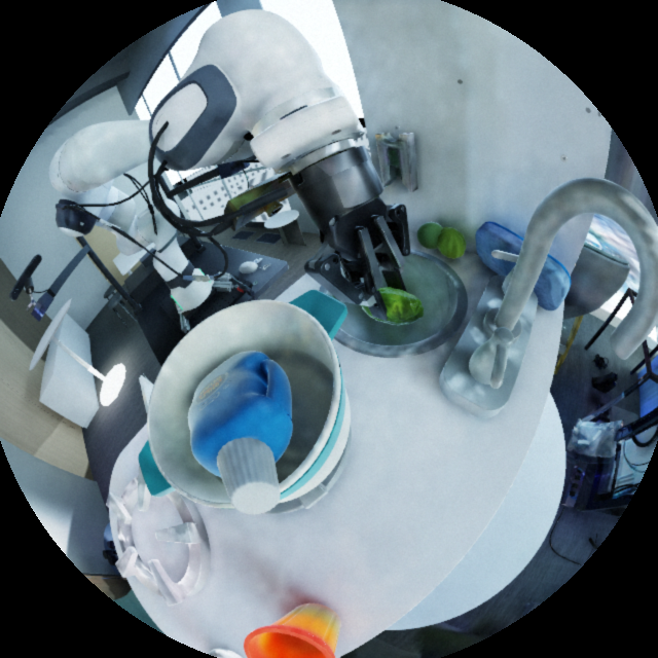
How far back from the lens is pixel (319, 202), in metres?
0.173 meters
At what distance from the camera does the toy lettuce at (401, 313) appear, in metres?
0.241 meters
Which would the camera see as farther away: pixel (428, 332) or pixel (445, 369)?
pixel (428, 332)
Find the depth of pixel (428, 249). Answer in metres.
0.283 meters
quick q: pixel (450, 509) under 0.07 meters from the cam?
no
